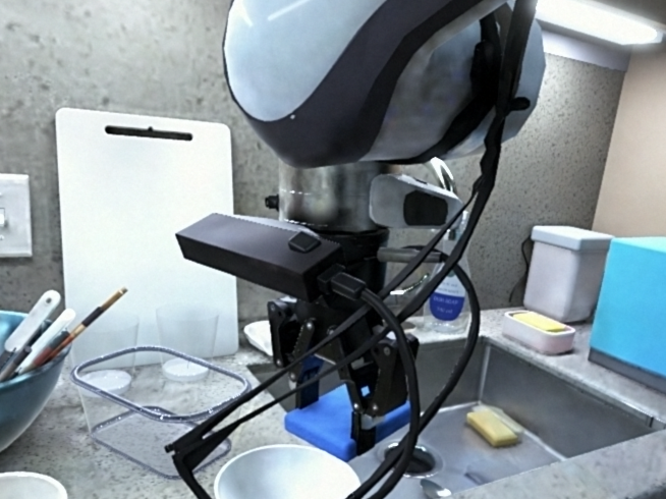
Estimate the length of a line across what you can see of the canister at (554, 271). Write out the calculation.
True size ≈ 16.0 cm
Endpoints: (530, 266), (600, 281)
Apparent size = √((600 − 530)² + (281 − 266)²) = 72 px
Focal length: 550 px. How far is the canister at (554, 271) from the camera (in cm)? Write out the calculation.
Distance = focal length × true size / apparent size = 550 × 16.0 / 72 = 122.2 cm
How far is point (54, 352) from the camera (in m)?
0.56
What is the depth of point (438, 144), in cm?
28.2
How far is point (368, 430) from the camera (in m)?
0.43
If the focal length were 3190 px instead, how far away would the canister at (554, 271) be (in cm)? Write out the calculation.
Distance = focal length × true size / apparent size = 3190 × 16.0 / 72 = 708.9 cm
